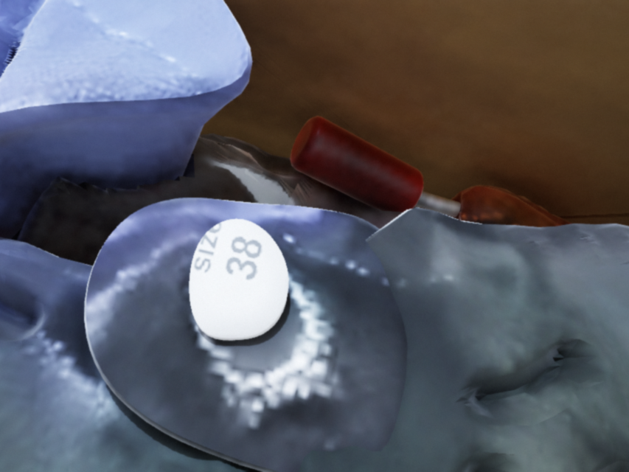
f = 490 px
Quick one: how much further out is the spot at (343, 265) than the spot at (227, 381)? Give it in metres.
0.038
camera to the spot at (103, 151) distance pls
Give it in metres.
0.204
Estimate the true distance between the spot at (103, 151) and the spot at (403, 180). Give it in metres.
0.166
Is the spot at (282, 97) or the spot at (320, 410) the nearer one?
spot at (320, 410)
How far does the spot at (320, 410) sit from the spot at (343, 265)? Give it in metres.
0.054
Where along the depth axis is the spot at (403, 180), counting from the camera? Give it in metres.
0.293
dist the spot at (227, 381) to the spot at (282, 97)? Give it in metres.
0.215
